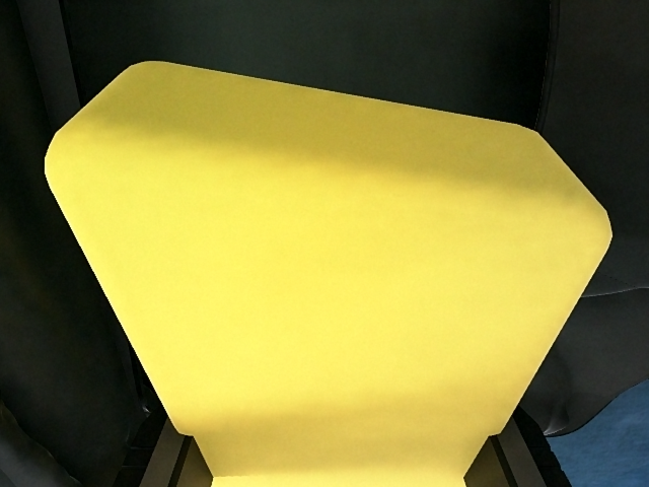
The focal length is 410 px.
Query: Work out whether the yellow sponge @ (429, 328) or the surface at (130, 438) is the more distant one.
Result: The surface at (130, 438).
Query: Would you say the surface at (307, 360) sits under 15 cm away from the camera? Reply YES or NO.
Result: YES.
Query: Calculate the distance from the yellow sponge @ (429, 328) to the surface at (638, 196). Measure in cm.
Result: 7.7 cm.
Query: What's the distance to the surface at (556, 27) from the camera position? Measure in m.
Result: 0.095 m.
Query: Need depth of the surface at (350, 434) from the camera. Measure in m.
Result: 0.081 m.
